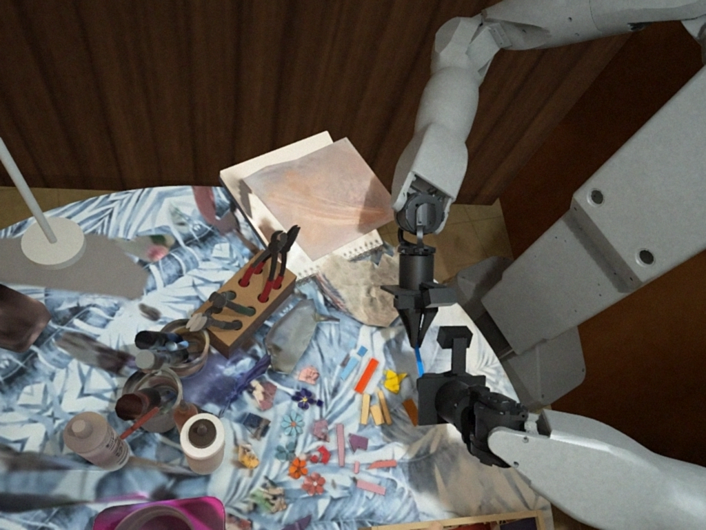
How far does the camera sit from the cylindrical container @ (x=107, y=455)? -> ~66.9 cm
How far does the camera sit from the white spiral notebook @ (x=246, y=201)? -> ~101.1 cm
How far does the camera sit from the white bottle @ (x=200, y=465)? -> ~69.7 cm
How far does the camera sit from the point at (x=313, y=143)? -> ~112.7 cm
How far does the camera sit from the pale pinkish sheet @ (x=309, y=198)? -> ~105.0 cm
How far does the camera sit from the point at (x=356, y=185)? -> ~109.5 cm
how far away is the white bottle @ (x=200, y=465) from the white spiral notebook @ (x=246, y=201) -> ~51.5 cm
